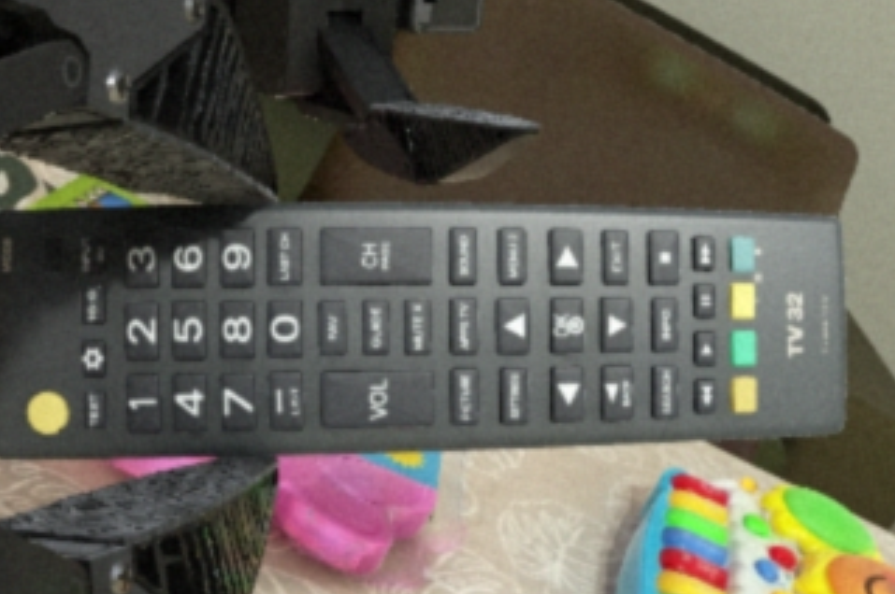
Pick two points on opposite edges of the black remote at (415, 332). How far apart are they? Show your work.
True span ~ 4.7 cm
Opposite edges: (413, 202), (418, 450)
Span in pixels = sqrt((418 - 413)**2 + (450 - 202)**2) = 248 px
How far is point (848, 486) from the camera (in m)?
1.843
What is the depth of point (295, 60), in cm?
40.1
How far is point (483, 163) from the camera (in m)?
0.368
